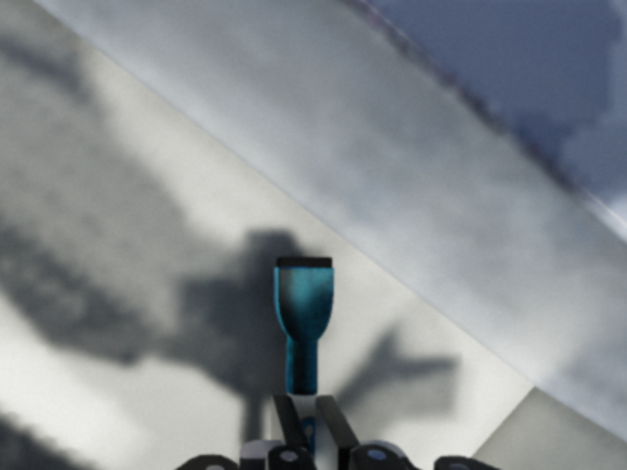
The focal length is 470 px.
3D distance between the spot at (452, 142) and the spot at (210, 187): 5 inches
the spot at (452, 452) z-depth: 8 inches
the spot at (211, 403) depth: 7 inches
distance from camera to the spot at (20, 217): 6 inches
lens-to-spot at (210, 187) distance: 7 inches
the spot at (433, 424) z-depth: 8 inches
